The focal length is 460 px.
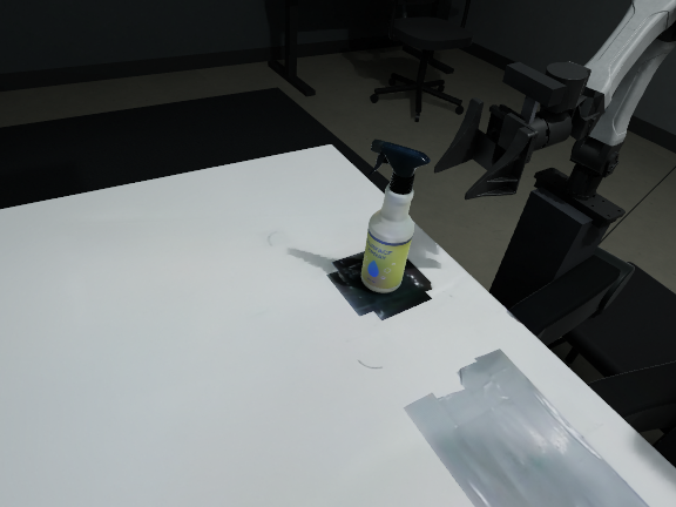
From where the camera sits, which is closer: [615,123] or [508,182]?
[508,182]

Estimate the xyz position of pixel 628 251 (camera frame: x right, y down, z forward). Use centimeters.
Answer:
(137.4, -0.8, 215.2)

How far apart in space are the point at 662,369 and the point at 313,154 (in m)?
0.872

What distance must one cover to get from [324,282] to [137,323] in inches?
11.32

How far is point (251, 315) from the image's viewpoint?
2.323ft

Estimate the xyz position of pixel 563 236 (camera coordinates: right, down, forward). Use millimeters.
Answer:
(500, -38, 1011)

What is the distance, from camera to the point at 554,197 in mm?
1035

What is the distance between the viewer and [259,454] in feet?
1.802

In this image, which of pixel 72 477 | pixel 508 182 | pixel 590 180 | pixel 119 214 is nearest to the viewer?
pixel 72 477

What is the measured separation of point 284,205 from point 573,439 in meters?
0.626

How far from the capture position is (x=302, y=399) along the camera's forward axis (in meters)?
0.607

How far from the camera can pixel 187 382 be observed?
0.614 metres

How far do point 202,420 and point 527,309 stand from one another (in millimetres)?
735

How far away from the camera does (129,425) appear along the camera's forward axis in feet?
1.854

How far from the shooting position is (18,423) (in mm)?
558

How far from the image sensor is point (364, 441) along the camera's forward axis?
1.870ft

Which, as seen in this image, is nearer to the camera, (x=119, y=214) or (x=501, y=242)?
(x=119, y=214)
